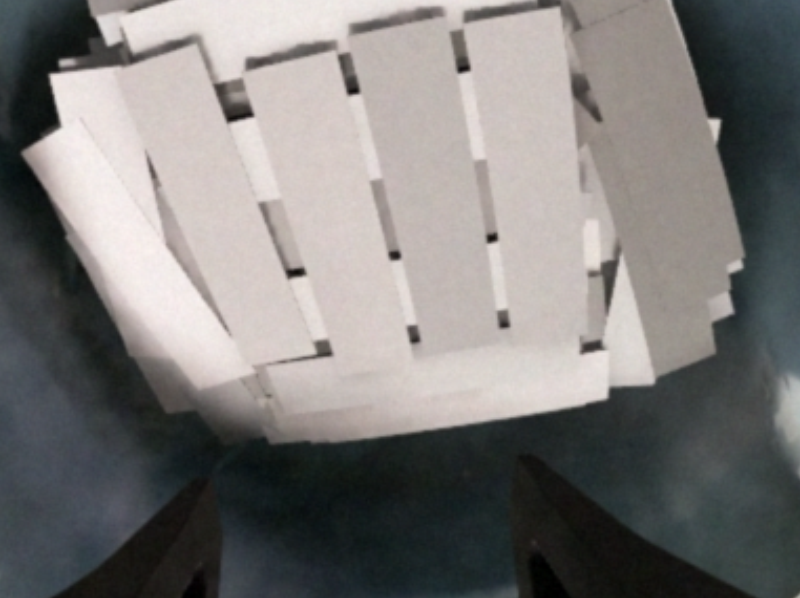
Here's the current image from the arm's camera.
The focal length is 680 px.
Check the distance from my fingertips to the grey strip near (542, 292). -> 200 millimeters.
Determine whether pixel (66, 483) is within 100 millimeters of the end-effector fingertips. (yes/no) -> No.
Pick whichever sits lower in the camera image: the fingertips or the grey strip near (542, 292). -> The fingertips.
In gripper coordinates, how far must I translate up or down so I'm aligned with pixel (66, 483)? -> 123 millimeters down.
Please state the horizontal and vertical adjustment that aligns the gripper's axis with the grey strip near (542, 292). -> 84 millimeters to the right, 54 millimeters down.
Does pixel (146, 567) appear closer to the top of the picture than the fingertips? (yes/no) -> No.
